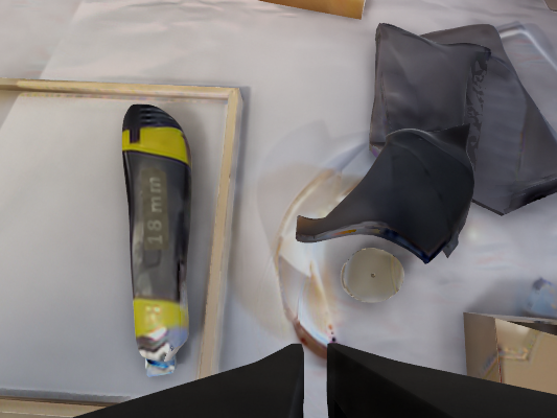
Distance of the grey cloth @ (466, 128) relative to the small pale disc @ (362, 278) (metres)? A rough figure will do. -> 0.11 meters
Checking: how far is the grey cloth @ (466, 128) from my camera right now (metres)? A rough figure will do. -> 0.20 meters
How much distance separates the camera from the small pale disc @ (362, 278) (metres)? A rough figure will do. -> 0.19 meters
